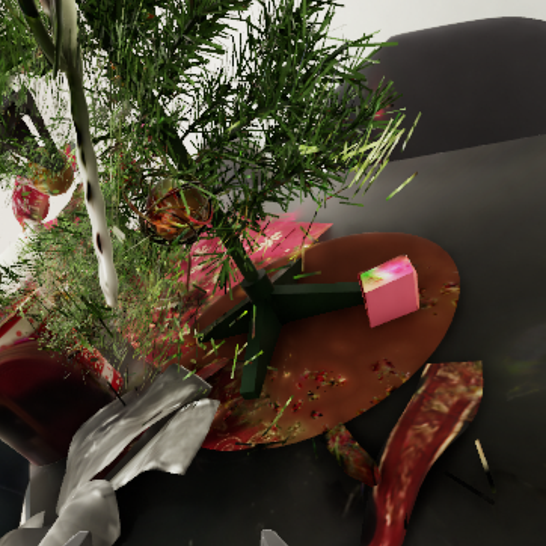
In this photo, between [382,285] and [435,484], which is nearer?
[435,484]

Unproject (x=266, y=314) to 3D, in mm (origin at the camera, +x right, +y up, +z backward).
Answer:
(-13, -48, -352)

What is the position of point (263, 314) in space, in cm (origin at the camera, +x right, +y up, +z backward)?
(-1.5, -4.8, -34.7)

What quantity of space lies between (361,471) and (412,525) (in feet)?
0.108

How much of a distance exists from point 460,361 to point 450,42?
38.0cm

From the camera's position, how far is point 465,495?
0.185 meters

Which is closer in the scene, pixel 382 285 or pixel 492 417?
pixel 492 417

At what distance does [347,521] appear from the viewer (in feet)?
0.627

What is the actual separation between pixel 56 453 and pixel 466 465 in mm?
385

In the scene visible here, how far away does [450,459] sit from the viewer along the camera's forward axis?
204 millimetres

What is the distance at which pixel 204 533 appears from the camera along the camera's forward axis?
213 mm

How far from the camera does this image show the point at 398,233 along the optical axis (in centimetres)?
42.9

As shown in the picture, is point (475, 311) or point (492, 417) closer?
point (492, 417)

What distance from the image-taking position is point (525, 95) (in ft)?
1.620

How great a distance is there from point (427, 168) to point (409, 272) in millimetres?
268

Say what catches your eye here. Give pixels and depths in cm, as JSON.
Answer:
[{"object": "round ornament", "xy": [172, 220], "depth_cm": 17.4}, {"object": "small pink gift box", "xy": [394, 297], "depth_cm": 30.5}]

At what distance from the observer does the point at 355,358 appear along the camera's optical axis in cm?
29.3

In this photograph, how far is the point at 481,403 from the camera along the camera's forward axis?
22.8 centimetres
